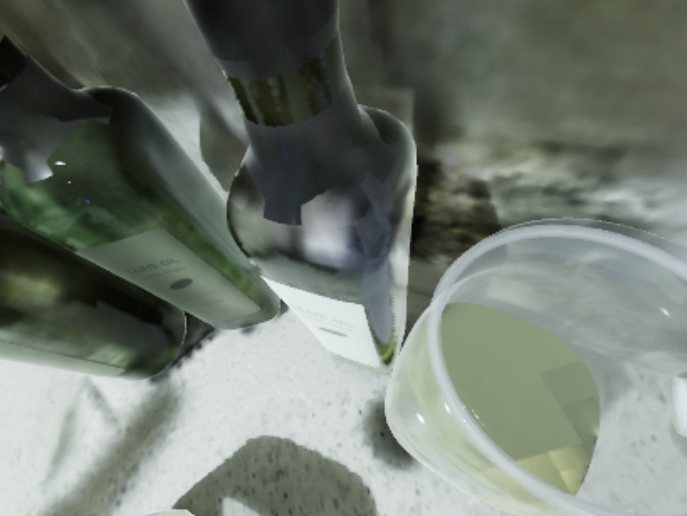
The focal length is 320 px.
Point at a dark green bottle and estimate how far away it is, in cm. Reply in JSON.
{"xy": [116, 157], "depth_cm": 13.1}
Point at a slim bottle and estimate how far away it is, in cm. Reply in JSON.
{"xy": [244, 2], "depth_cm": 4.6}
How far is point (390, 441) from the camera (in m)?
0.228
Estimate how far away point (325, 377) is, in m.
0.260
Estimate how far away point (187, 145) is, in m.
0.233
